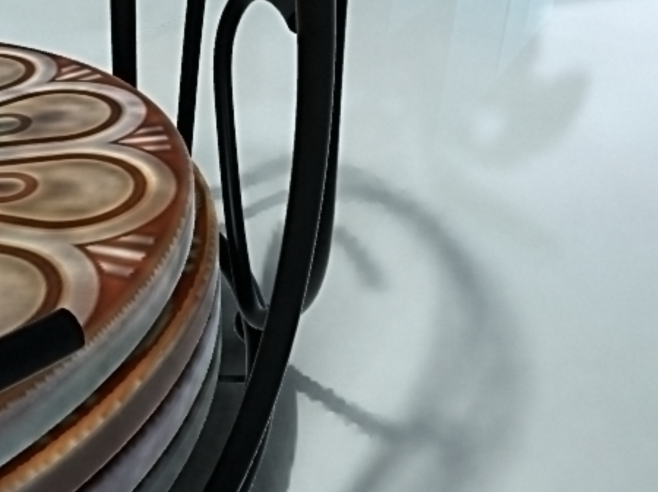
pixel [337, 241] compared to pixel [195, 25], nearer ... pixel [195, 25]
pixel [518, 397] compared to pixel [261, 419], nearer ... pixel [261, 419]
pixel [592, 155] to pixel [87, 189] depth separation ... 9.1 centimeters
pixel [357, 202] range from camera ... 14.5 centimeters
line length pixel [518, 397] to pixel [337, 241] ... 4.1 centimeters
